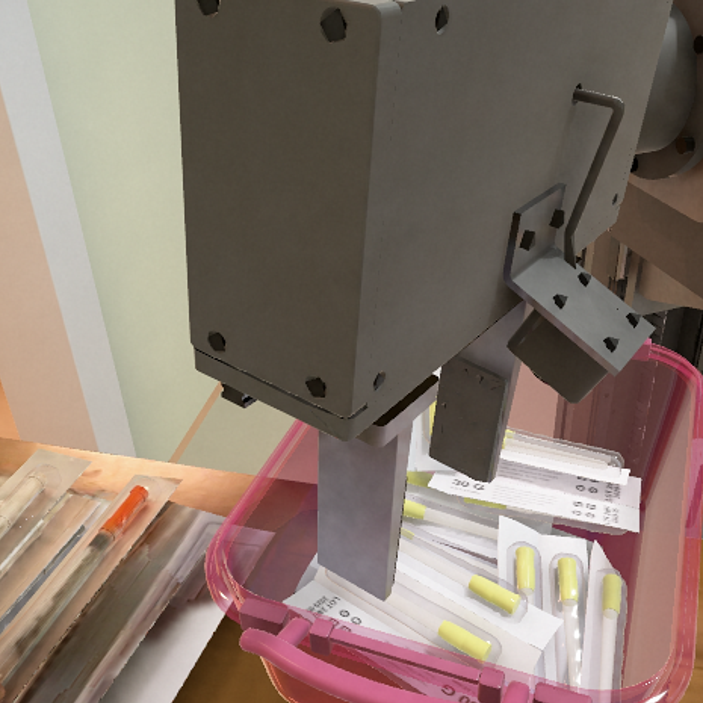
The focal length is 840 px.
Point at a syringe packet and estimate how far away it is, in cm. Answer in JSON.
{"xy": [20, 495], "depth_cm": 33.9}
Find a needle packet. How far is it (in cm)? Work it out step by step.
Position in the image: (602, 576)
Endpoints: (586, 614), (625, 617)
Span in the image = √((625 − 586)² + (617 − 614)²) = 39 px
Physical span ≈ 1.4 cm
Depth = focal length × physical span ÷ span in the image = 840 × 1.4 ÷ 39 = 30.2 cm
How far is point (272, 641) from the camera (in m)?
0.223
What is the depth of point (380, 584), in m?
0.247
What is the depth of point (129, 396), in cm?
160.9
